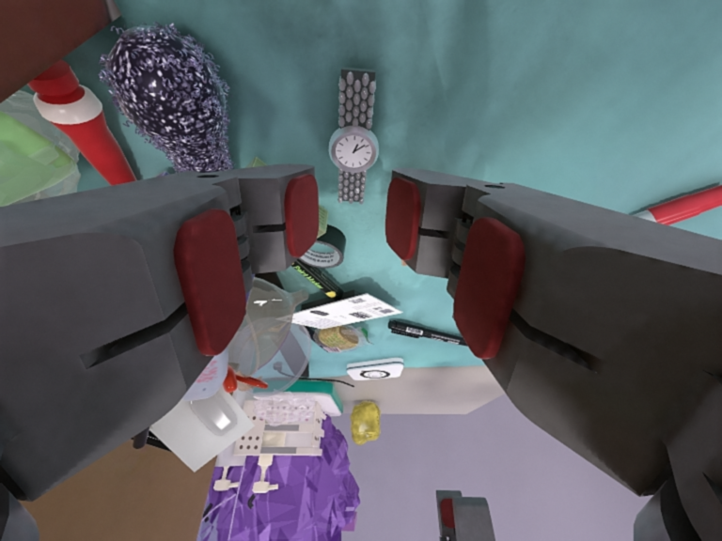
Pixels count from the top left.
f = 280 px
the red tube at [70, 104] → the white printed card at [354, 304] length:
21.6 centimetres.
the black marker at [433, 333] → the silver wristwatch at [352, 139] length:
27.6 centimetres.
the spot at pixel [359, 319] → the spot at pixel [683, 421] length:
28.6 centimetres.
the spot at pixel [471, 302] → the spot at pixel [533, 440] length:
195.3 centimetres.
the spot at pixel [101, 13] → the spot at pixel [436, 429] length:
184.4 centimetres.
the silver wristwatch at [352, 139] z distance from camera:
14.8 centimetres.
